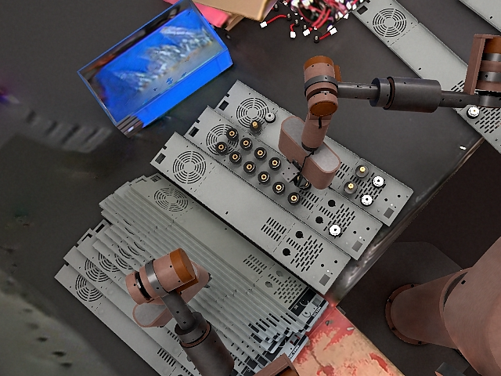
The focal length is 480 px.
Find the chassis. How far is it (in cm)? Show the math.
Position in the image: (192, 223)
Endpoints: (142, 180), (319, 316)
Apparent size = √((319 − 142)² + (316 − 180)²) = 223 px
Physical size ≈ 54.0 cm
Depth = focal length × physical size ÷ apparent size = 480 × 54.0 ÷ 223 = 116.2 cm
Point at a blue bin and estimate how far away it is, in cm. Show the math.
Position in the image: (165, 44)
Endpoints: (101, 105), (212, 27)
Apparent size = √((212 − 101)² + (105 − 27)²) = 136 px
Physical size ≈ 36.1 cm
Depth = focal length × physical size ÷ apparent size = 480 × 36.1 ÷ 136 = 127.4 cm
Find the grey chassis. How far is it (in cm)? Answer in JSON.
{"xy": [384, 214], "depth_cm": 112.5}
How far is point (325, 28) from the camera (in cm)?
126.8
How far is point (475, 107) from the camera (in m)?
1.149
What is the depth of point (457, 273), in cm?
99.8
